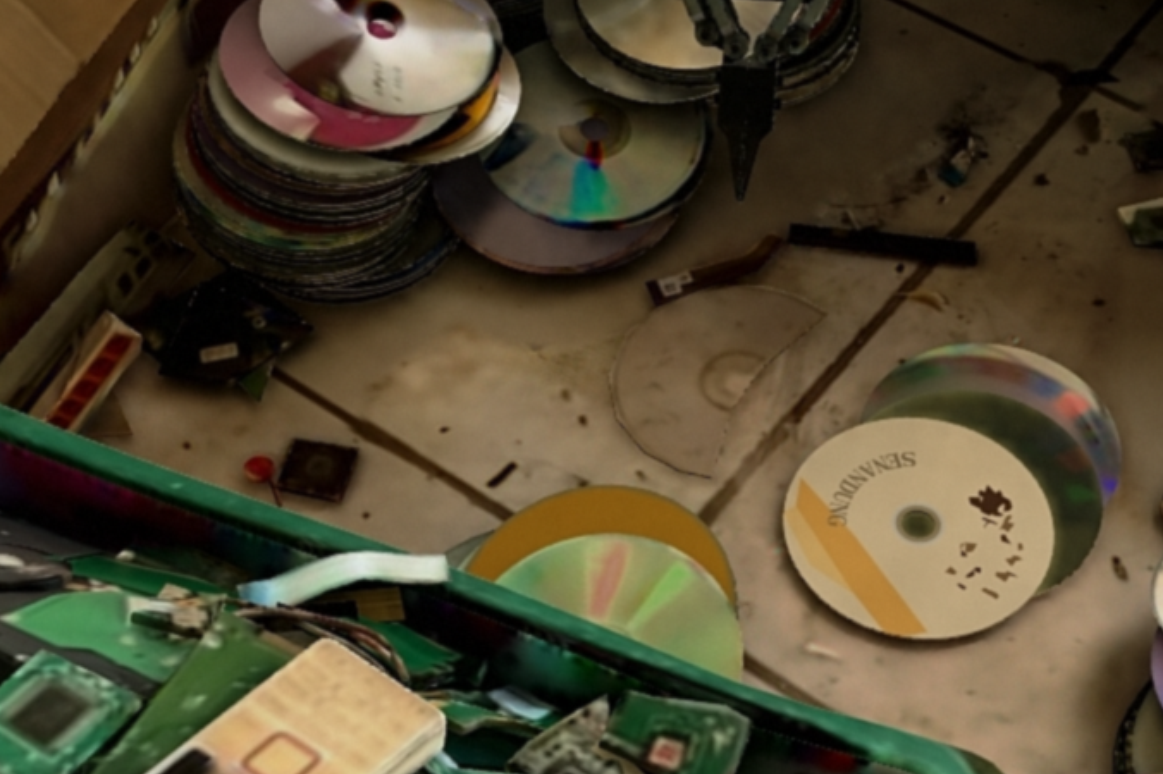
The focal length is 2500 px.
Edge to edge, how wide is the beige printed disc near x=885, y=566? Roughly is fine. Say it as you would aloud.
Five inches.

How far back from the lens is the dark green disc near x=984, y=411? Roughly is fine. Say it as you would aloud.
Forty-five inches.

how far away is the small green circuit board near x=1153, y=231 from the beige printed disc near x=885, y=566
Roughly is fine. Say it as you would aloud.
Ten inches.

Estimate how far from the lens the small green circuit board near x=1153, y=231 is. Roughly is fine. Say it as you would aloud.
Forty-eight inches.

